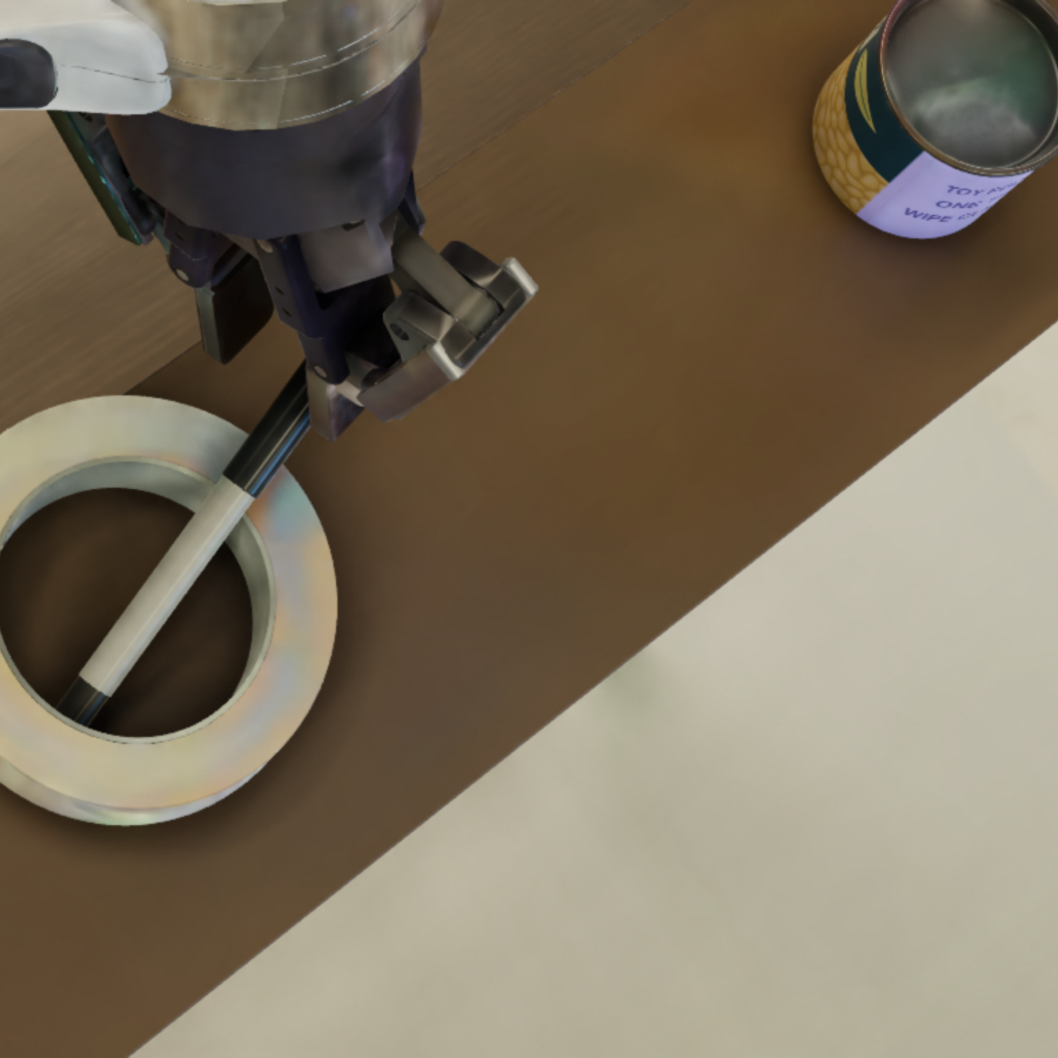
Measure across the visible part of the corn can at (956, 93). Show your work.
Physical span ~ 8.4 cm
Opposite edges: (833, 191), (1057, 14)
Apparent span = sqrt((1057 - 833)**2 + (191 - 14)**2) = 285 px
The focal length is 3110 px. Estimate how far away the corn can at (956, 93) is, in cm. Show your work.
Distance from the camera = focal length * physical span / apparent span = 3110 * 8.4 / 285 = 91.7 cm
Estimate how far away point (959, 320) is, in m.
0.945
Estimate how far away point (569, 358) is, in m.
0.909
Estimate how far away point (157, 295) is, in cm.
102.1
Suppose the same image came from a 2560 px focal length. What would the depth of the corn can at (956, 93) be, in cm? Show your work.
Distance from the camera = focal length * physical span / apparent span = 2560 * 8.4 / 285 = 75.5 cm
